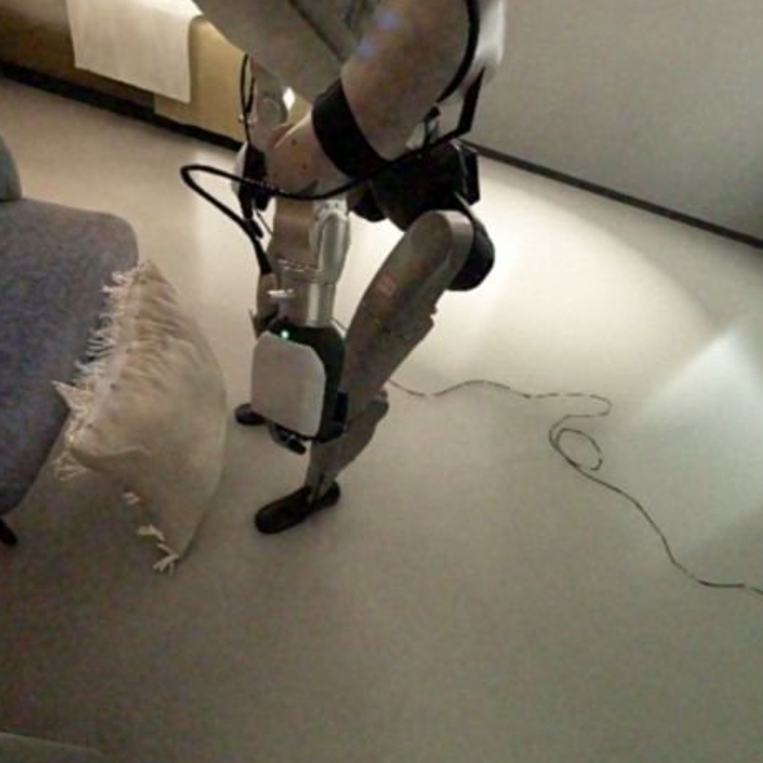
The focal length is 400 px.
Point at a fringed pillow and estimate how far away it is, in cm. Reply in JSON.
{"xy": [141, 441], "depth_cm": 57.9}
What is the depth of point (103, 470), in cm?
53.8
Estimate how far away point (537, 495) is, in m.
1.129
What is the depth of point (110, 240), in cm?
77.5
